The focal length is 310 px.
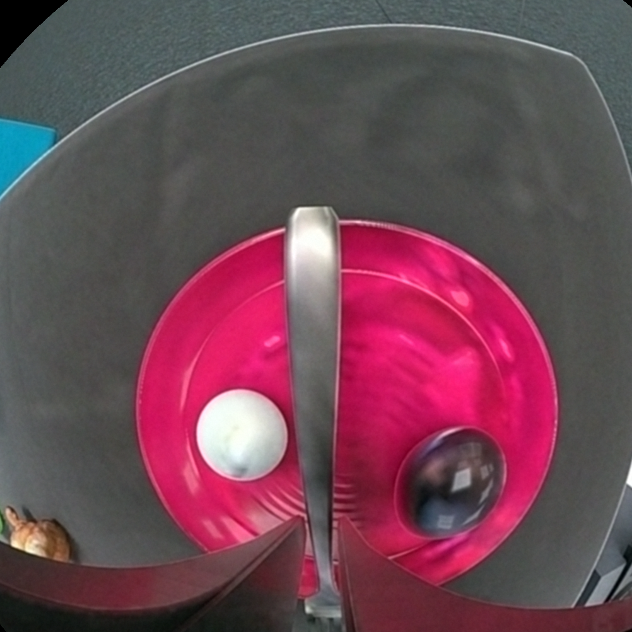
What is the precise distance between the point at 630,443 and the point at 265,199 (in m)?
0.259

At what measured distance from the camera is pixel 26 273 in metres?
0.150

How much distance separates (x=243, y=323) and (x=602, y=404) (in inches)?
7.70

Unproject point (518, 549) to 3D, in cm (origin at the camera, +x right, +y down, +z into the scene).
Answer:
(12.5, 14.5, 12.0)

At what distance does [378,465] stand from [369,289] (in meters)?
0.078

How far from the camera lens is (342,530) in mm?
64

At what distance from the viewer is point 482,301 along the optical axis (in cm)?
10.5

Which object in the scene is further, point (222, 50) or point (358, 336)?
point (222, 50)

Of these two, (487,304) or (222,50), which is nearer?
(487,304)

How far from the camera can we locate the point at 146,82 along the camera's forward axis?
2.357ft

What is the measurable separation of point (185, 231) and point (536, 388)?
0.561 feet

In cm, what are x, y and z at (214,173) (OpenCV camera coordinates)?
(-4.9, -6.7, 12.9)

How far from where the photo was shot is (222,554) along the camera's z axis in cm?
4.2

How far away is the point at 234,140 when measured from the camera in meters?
0.128

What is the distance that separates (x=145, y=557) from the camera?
153 mm

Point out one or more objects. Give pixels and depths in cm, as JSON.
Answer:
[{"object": "white ball", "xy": [259, 432], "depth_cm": 9.8}, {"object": "silver fork", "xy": [304, 325], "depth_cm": 7.6}]

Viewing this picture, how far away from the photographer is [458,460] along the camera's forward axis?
8.6cm

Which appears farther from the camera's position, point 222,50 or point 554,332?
point 222,50
